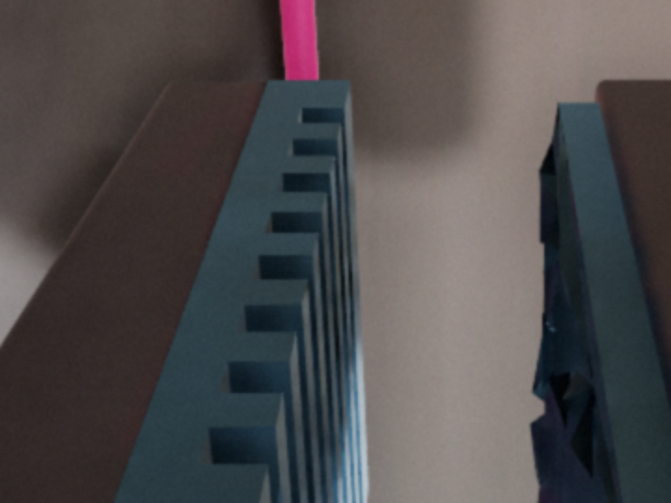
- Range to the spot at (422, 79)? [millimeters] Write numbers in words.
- ninety-five millimetres
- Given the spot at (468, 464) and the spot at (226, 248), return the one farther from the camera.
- the spot at (468, 464)
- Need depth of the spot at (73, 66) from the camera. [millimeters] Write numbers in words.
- eighty-five millimetres
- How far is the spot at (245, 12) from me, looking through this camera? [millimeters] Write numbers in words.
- eighty-eight millimetres
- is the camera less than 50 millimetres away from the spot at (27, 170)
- no
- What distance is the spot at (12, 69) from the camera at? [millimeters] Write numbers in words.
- eighty-four millimetres
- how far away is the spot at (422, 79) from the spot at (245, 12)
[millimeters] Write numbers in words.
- thirteen millimetres
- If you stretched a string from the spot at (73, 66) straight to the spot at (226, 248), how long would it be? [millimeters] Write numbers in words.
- thirty-three millimetres
